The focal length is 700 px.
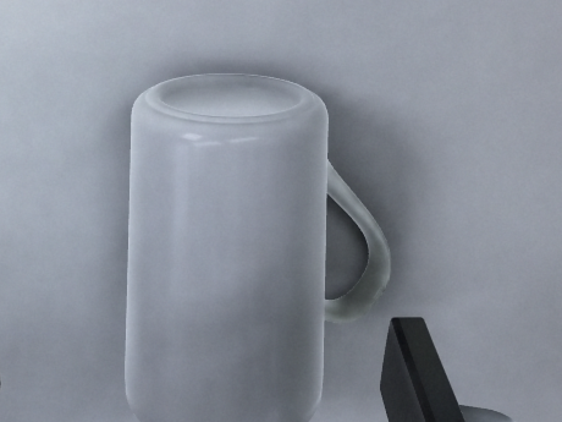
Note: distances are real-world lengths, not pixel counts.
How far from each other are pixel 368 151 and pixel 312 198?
0.215 feet

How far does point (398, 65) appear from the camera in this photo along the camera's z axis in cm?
28.1

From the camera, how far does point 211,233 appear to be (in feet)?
0.748

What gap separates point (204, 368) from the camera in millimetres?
247

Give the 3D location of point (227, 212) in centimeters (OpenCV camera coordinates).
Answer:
(-1.7, 0.0, 22.5)

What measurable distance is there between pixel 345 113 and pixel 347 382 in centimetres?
14.7

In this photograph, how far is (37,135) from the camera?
0.936 ft

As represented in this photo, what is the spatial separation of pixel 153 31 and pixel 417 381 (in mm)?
186

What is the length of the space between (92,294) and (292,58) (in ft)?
0.478

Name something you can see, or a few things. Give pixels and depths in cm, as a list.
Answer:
- white mug (241, 367): 24.8 cm

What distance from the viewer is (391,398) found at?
14.7cm

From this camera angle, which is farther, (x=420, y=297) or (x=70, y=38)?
(x=420, y=297)

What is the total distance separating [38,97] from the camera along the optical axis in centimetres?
27.7

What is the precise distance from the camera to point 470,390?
36.6 centimetres

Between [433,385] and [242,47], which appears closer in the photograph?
[433,385]

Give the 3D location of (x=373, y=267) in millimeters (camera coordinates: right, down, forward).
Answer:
(41, 25, 317)

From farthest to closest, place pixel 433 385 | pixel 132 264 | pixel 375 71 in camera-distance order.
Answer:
1. pixel 375 71
2. pixel 132 264
3. pixel 433 385

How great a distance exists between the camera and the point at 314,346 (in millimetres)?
269
